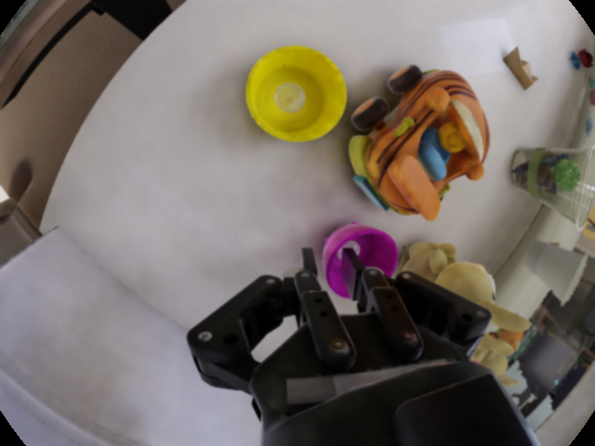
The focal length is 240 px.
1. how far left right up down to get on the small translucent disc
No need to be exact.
Slide 3 cm to the left and 11 cm up.
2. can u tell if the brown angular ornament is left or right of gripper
Going by the photo, right.
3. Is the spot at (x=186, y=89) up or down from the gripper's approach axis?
In the gripper frame, the vertical direction toward the spot at (x=186, y=89) is up.
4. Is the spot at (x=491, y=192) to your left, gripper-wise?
No
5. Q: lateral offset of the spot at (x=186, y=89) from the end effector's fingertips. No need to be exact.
10 cm to the left to line up with the spot at (x=186, y=89).
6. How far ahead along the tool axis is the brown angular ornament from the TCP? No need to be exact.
3 cm more.
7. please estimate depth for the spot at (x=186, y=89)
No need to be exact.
Somewhere near 14 cm.
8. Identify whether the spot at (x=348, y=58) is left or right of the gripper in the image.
Easy: right.
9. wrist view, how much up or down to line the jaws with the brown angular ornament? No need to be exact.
I'd say 20 cm up.
